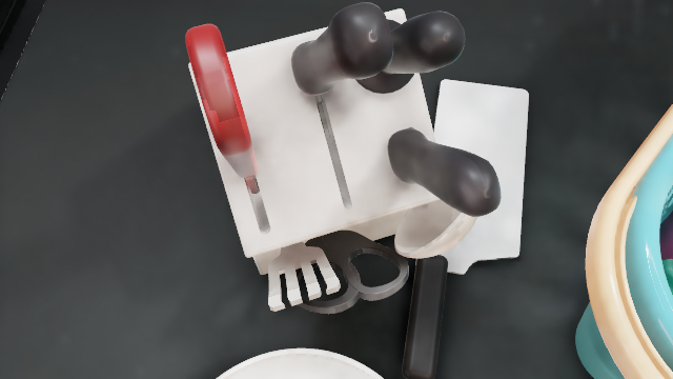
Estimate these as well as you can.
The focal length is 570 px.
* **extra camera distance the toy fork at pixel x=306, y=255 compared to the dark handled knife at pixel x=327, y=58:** 6.9 cm
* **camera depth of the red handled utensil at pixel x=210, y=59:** 9.1 cm
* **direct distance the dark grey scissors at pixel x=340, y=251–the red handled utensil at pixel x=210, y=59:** 14.4 cm
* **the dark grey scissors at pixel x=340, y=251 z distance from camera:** 22.7 cm
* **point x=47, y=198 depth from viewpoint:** 29.9 cm
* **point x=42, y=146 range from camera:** 31.1 cm
